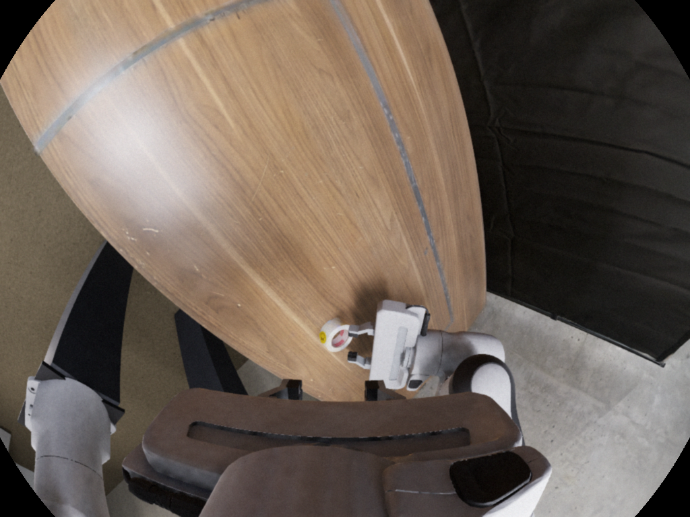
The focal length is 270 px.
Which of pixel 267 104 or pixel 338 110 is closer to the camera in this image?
pixel 267 104

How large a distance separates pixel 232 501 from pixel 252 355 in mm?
422

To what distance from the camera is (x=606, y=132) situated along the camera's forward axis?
1.022 ft

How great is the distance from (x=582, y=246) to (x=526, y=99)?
0.448m

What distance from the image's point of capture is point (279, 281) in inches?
16.51

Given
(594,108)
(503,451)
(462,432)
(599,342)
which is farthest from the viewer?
(599,342)

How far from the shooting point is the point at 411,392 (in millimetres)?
951

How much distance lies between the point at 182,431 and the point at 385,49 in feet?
1.828

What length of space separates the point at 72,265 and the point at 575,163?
1754 millimetres

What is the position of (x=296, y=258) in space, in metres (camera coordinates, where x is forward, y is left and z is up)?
(0.424, 0.077, -0.001)

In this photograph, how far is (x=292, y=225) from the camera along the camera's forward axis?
39.9 centimetres

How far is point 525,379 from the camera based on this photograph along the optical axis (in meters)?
0.824

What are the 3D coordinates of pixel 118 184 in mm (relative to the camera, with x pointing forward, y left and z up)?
(228, 268, 87)

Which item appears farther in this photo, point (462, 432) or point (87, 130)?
point (87, 130)

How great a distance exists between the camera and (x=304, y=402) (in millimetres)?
142

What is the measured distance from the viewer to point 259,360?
446 millimetres

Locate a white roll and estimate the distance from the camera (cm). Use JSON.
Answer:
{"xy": [341, 340], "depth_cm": 53.6}

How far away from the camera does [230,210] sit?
13.08 inches
